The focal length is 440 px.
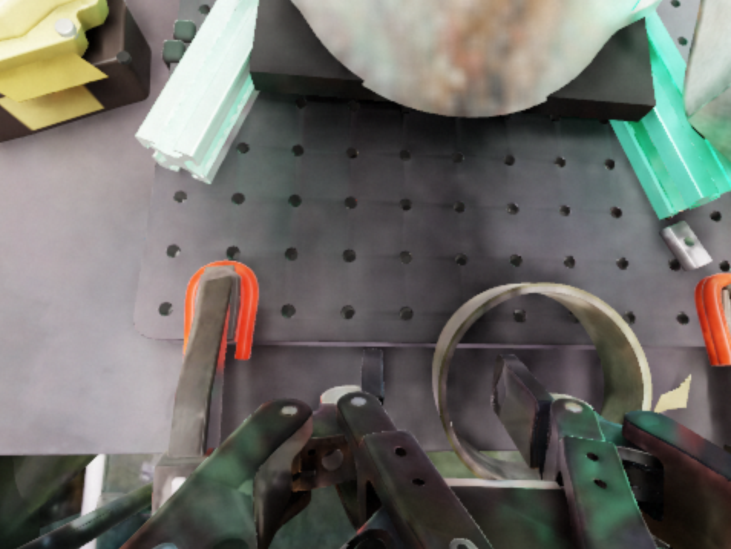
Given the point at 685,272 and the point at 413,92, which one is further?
the point at 685,272

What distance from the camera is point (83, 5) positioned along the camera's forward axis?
0.179 metres

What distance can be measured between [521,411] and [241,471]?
89 mm

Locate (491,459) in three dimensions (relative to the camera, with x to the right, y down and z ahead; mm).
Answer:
(54, 79, 186)

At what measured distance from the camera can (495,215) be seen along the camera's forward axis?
20.2cm

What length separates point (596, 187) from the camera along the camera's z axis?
0.208m

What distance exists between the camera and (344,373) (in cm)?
19.5

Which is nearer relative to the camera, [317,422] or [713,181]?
[317,422]

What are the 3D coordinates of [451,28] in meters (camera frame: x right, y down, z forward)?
(0.029, -0.082, 0.145)

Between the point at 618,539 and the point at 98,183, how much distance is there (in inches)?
9.28

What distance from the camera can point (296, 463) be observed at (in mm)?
114

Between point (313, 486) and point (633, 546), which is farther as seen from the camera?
point (313, 486)

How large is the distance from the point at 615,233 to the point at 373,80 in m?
0.132

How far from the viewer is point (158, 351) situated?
194mm

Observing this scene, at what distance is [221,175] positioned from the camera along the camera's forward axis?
202 mm

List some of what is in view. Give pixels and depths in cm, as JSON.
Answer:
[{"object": "tape roll", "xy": [622, 388], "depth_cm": 17.6}, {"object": "slot nut", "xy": [675, 235], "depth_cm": 19.7}]

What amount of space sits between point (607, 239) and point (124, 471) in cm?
106.9

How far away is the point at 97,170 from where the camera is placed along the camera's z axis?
21.4 cm
